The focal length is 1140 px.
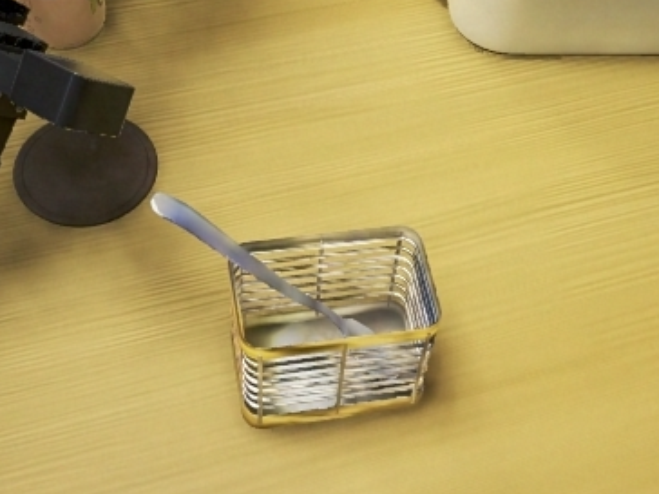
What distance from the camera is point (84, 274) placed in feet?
2.504

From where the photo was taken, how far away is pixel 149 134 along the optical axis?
830mm

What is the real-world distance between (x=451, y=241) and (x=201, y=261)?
0.564ft

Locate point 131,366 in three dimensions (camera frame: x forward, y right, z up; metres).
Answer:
(0.728, -0.125, -0.075)

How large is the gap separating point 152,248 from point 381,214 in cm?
15.9

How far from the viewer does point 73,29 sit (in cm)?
85.2

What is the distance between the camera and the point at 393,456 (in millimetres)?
702

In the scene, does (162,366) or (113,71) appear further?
(113,71)

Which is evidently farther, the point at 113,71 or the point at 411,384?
the point at 113,71

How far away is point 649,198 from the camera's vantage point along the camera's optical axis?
0.818m

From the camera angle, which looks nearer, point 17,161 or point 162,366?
point 162,366

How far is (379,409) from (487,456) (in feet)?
0.238

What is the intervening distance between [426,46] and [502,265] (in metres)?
0.206

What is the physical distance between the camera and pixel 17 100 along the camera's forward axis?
58.4 cm

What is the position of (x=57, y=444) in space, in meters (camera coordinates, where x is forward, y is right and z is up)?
(0.697, -0.164, -0.119)

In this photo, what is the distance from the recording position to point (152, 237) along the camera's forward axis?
781 millimetres

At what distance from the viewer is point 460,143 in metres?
0.837
